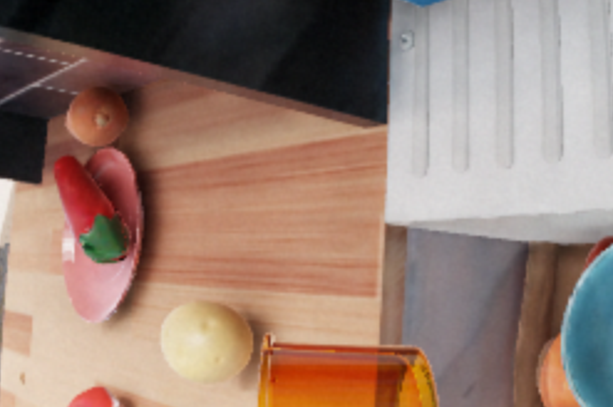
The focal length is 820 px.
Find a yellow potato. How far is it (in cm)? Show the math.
Location: (209, 326)
Endpoints: (207, 300), (207, 384)
Size in the image = 384 - 300 = 84 px
Actual size ~ 3.4 cm
Distance from the camera = focal length * actual size / size in the image = 820 * 3.4 / 84 = 33.2 cm
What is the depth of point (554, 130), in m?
0.228
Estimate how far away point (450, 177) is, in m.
0.260
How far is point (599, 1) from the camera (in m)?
0.221
